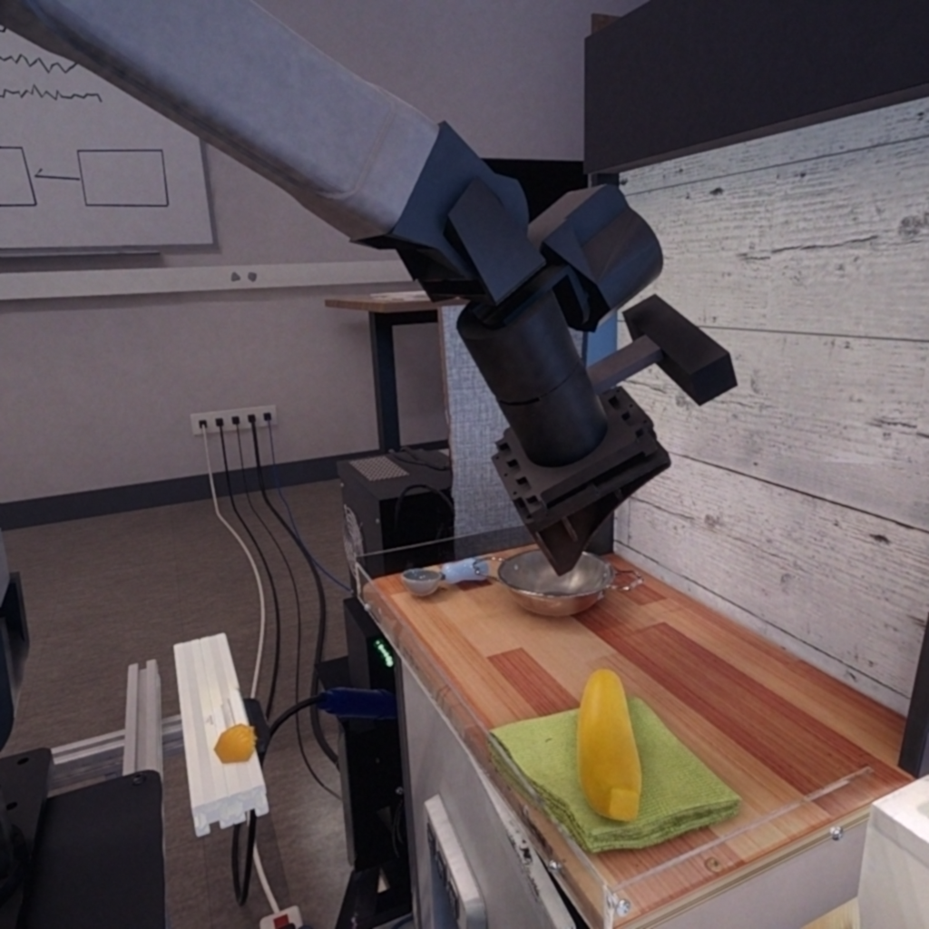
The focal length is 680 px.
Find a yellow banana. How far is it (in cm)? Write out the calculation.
Position in the image: (615, 762)
Edges: (577, 747), (635, 743)
Size in the image = √((635 − 577)² + (747 − 743)²) = 58 px
True size ≈ 3.0 cm
Depth = focal length × true size ÷ size in the image = 680 × 3.0 ÷ 58 = 35.2 cm
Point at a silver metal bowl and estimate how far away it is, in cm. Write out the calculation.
Position in the image: (538, 596)
Edges: (491, 579), (634, 587)
Size in the image = √((634 − 491)² + (587 − 579)²) = 143 px
True size ≈ 11.6 cm
Depth = focal length × true size ÷ size in the image = 680 × 11.6 ÷ 143 = 55.2 cm
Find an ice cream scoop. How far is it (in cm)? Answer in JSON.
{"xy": [425, 586], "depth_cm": 58.5}
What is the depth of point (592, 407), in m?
0.41
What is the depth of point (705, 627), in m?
0.53
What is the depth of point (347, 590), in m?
1.82
